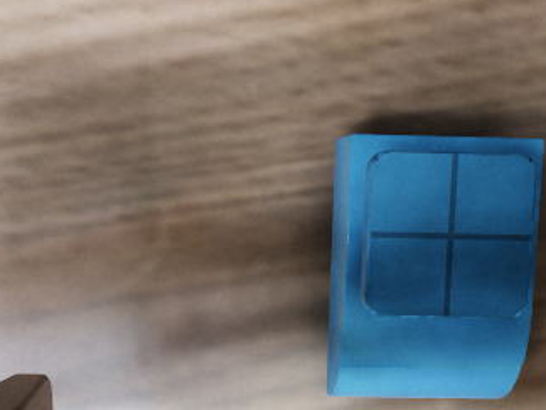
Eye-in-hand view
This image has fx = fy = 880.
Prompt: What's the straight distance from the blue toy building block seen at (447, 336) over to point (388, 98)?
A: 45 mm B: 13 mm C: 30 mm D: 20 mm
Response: A: 45 mm

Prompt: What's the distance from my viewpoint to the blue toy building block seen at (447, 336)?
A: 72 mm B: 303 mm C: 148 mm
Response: C: 148 mm

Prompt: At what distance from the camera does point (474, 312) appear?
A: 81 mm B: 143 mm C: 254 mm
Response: B: 143 mm

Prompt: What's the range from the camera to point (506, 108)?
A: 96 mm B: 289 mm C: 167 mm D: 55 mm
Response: C: 167 mm

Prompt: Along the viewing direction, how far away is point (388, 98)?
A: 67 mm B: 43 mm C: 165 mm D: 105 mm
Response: C: 165 mm

